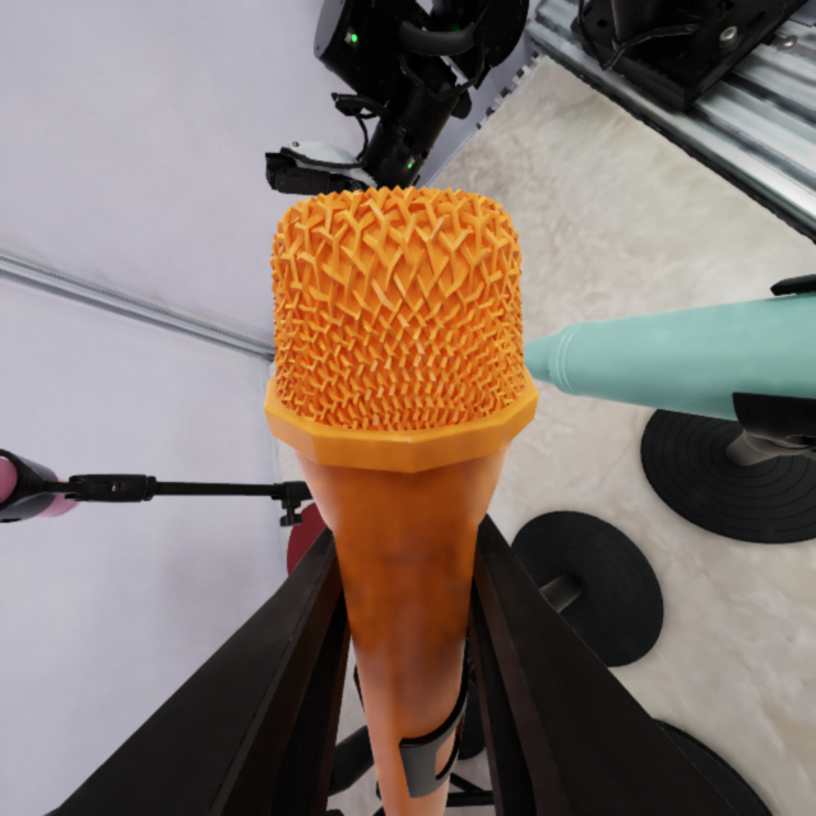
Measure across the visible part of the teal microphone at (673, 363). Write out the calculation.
True size ≈ 3.0 cm
Endpoints: (667, 311), (680, 411)
Apparent size = √((680 - 667)² + (411 - 311)²) = 101 px
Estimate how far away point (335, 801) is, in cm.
39.9
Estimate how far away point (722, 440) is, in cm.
22.8
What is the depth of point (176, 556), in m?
0.477
